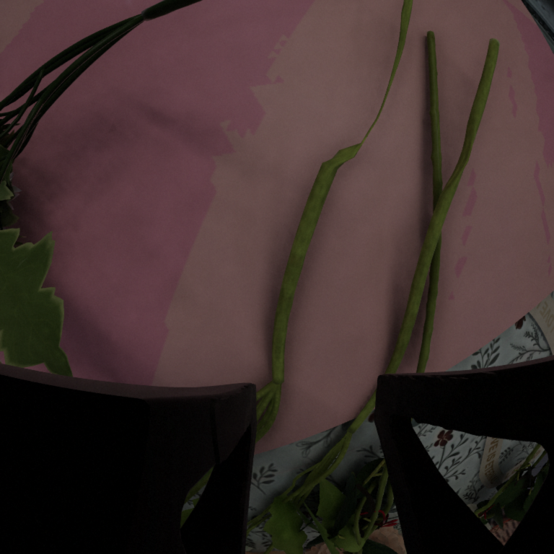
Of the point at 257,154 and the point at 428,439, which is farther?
the point at 428,439

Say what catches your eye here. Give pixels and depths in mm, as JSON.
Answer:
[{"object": "peach poppy spray", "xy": [288, 537], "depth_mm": 142}]

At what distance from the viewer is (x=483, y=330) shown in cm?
14.3

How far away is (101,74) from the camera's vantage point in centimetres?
10.8

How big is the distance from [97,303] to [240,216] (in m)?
0.09

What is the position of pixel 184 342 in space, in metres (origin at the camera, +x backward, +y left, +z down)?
(-0.139, 0.048, 0.034)

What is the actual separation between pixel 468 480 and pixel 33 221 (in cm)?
41.7

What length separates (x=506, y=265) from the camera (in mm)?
136

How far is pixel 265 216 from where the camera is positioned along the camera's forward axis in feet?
0.42

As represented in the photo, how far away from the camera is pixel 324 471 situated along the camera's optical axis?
152 mm

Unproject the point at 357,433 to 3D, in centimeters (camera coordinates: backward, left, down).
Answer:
(-15.9, -5.3, 10.3)

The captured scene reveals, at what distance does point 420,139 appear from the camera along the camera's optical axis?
121 mm

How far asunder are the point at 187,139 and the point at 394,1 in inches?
6.15

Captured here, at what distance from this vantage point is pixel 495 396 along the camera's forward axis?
0.03 metres

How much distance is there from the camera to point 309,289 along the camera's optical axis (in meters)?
0.14

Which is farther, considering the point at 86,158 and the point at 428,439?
the point at 428,439

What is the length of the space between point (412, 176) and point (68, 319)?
0.21m
